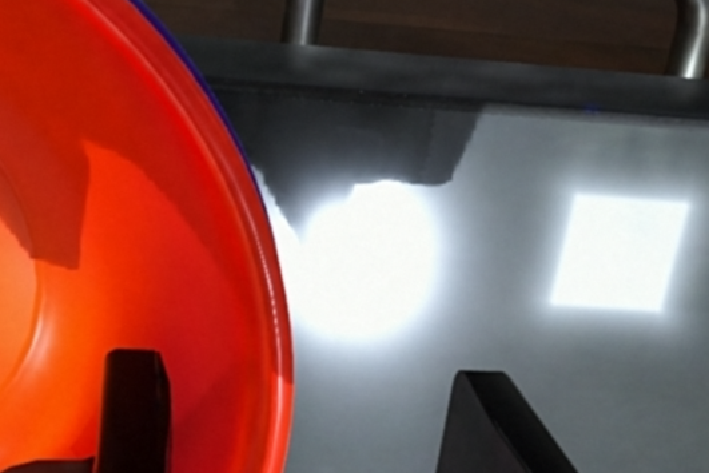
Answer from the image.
<question>Is the surface at 182,230 positioned to the left or right of the gripper in this frame?</question>
<answer>My answer: left.</answer>
<question>I'm the arm. In my wrist camera, how far is the surface at 182,230 above or below where I'm pointing, in centimeters? No need to be exact.</question>
<answer>2 cm up in the wrist view.</answer>
<question>Tell me the along-axis distance from the gripper's tips to the surface at 182,230. Measure in centimeters. No need to be exact.</question>
<answer>Roughly 2 cm.</answer>
